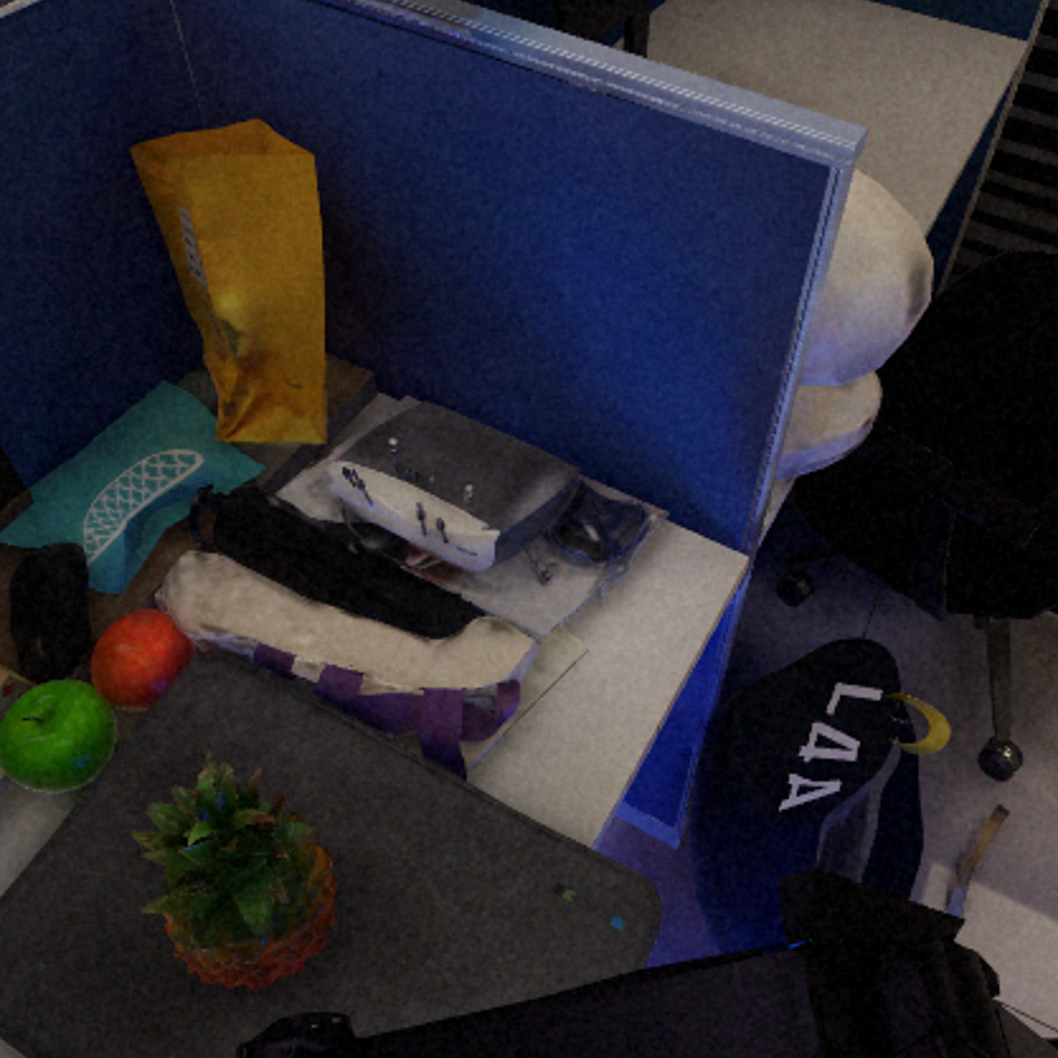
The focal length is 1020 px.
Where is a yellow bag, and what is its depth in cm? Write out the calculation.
Pixel: (219, 249)
Endpoints: (214, 129), (308, 443)
Size in pixels = sqrt((308 - 214)^2 + (443 - 129)^2) = 328 px
Real size ≈ 29.8 cm
Depth = focal length * real size / size in pixels = 1020 * 29.8 / 328 = 92.7 cm
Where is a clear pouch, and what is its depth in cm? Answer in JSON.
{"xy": [544, 602], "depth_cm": 90.0}
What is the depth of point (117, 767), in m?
0.761
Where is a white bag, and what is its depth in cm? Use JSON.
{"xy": [432, 696], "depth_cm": 81.5}
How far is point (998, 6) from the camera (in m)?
1.754
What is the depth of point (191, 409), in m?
1.002
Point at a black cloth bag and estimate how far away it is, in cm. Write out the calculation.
Pixel: (351, 561)
Endpoints: (190, 510), (479, 607)
Size in pixels = sqrt((479 - 190)^2 + (607 - 510)^2) = 305 px
Real size ≈ 27.2 cm
Depth = focal length * real size / size in pixels = 1020 * 27.2 / 305 = 91.0 cm
